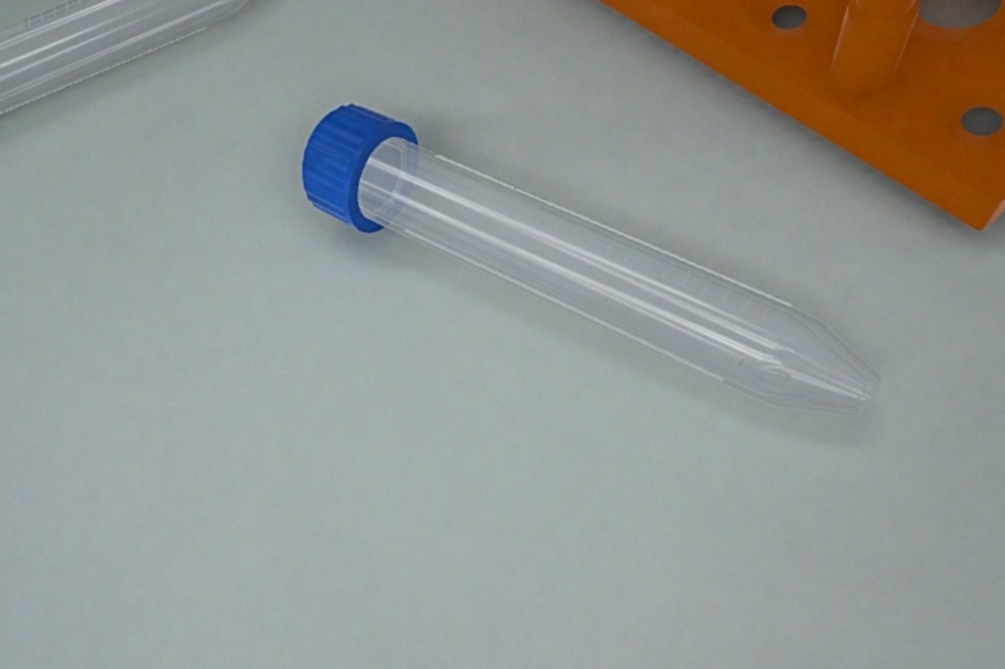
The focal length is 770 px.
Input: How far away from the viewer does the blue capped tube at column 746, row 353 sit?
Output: 11.3 cm
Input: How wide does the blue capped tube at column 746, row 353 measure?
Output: 1.5 cm
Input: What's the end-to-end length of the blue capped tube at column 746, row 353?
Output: 9.0 cm
